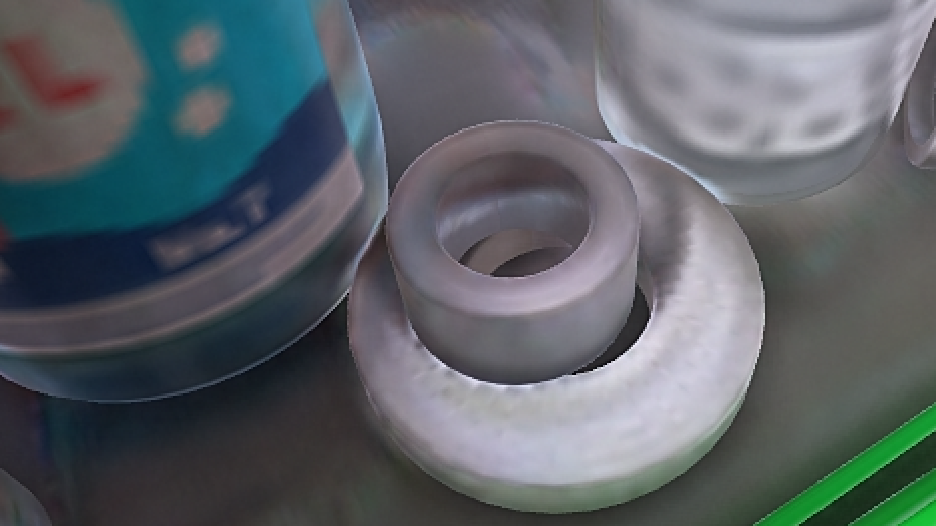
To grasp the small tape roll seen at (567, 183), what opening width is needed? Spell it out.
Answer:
Fifty-two millimetres.
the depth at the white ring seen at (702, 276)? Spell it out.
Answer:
Two hundred thirty-two millimetres.
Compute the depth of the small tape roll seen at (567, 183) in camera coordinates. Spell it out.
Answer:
Two hundred eighteen millimetres.
